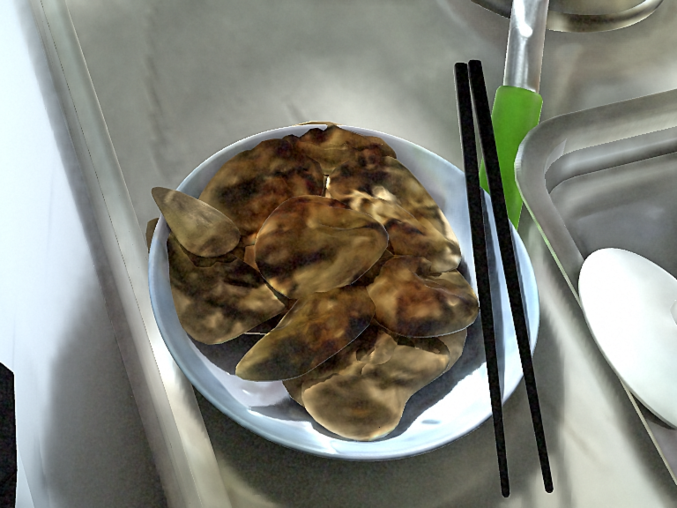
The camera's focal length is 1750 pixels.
Quick sanity check: the spot at (672, 335) more than 2000 mm out from the camera?
nope
Is the black chopstick at (472, 189) more than 500 mm from where the picture was taken?
yep
How far is the spot at (441, 294) from me, looking through this camera? Reply in plain English.
From the viewpoint of this photo, the spot at (441, 294) is 781 mm away.
Which of these two is further from the camera: the spot at (209, 397), the spot at (625, 145)? Reply in plain English.
Measured from the camera, the farther of the spot at (209, 397) and the spot at (625, 145) is the spot at (625, 145).
Say whether the spot at (475, 100) is located less than 1000 mm from the camera that shot this.
yep
Are the camera and the spot at (363, 260) separated by more than 1000 mm?
nope
At what distance from the camera does the spot at (222, 183) appear? Reply in plain English.
The camera is separated from the spot at (222, 183) by 805 mm.
